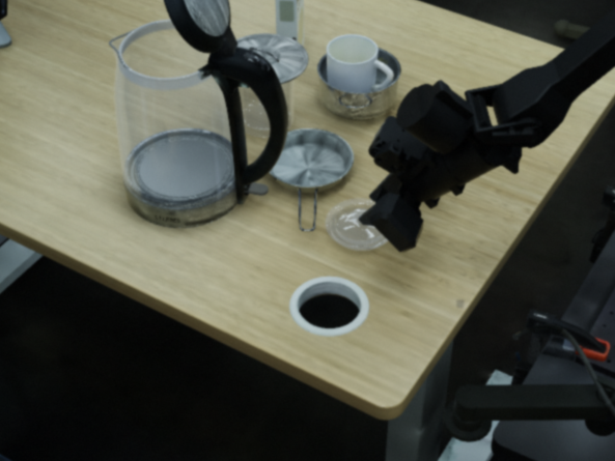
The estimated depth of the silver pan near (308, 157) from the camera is 1.53 m.
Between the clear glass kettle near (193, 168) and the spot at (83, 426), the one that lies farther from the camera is the spot at (83, 426).
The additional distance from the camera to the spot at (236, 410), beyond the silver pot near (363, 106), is 0.67 m.
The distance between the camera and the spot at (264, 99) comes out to 1.33 m.
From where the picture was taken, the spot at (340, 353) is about 1.28 m away.
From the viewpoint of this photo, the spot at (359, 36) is 1.59 m away.
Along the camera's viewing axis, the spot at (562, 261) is 2.50 m out.
